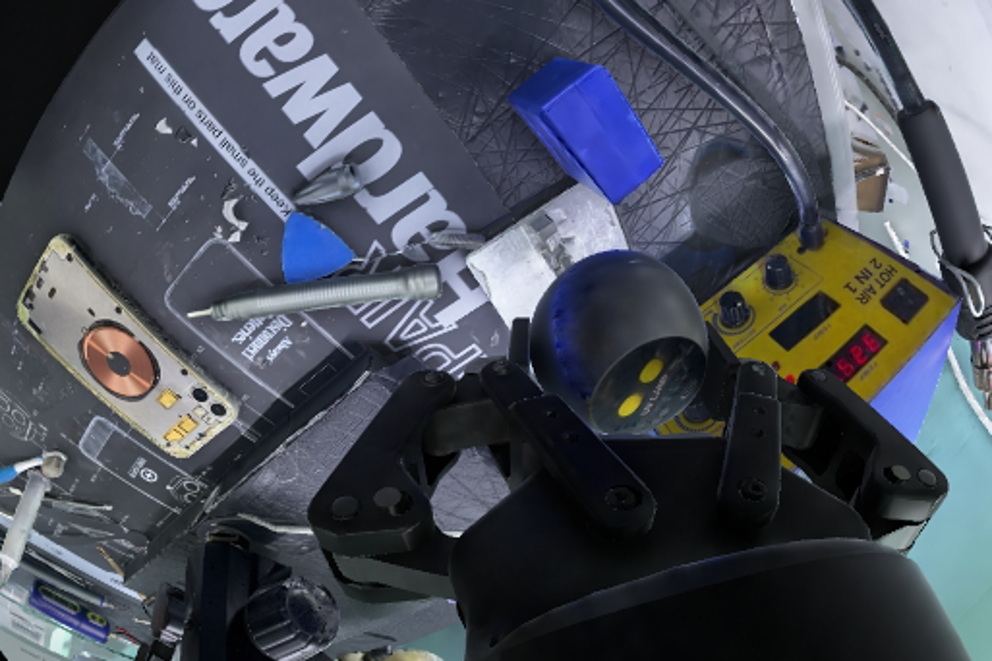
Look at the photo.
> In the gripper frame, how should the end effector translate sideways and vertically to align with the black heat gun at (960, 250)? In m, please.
right by 0.198m and up by 0.047m
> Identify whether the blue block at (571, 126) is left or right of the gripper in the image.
left
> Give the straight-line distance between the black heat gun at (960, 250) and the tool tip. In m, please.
roughly 0.204m
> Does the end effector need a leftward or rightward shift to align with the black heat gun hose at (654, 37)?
right
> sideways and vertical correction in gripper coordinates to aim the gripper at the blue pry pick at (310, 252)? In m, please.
left by 0.135m and up by 0.026m
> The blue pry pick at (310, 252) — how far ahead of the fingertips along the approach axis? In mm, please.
roughly 31mm
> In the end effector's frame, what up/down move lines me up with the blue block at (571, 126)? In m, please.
up by 0.077m
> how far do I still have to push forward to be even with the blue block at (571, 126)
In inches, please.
roughly 0.5in
